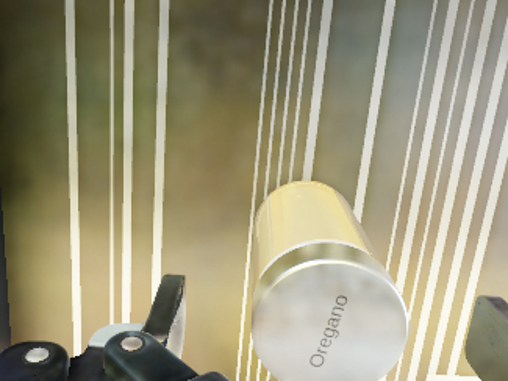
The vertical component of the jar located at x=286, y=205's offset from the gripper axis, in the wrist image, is 0.8 inches up.
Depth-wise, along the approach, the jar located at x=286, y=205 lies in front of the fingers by 1.3 inches.
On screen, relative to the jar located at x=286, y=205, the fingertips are lower.
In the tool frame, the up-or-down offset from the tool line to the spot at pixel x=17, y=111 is 2.0 inches up.
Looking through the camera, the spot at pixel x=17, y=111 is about 8.9 inches away.
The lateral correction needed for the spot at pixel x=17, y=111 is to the left.
